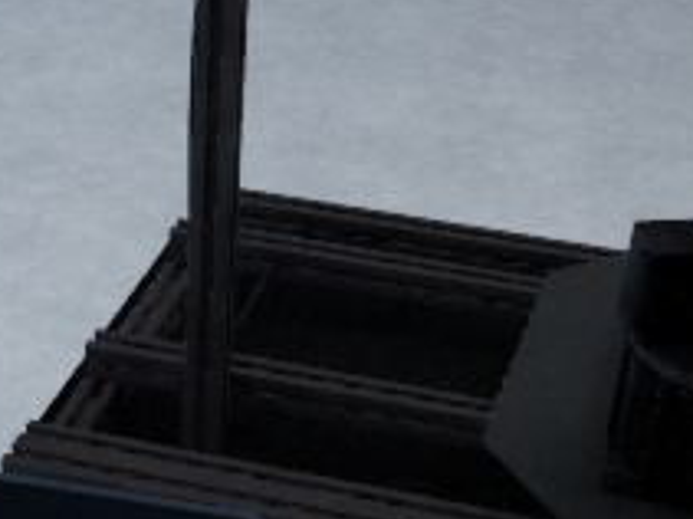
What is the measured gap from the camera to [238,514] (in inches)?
34.78

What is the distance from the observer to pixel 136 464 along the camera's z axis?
97.4 centimetres

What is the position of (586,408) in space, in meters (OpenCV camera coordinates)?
(0.119, 0.074, 1.011)

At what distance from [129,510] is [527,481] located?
0.19 metres

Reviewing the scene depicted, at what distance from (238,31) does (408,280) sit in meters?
0.27

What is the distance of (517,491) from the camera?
1051 mm

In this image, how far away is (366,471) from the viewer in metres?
1.06

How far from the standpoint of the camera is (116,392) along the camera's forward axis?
3.532 ft

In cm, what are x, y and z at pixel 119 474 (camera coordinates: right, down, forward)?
(-11.0, 10.4, 97.4)

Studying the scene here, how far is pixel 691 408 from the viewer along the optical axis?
911 mm

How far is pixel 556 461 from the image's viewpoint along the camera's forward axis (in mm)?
969

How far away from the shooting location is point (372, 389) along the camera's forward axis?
3.483 ft

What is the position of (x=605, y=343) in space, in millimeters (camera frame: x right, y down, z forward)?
(135, 44, 1066)

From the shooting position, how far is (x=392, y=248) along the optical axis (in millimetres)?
1233
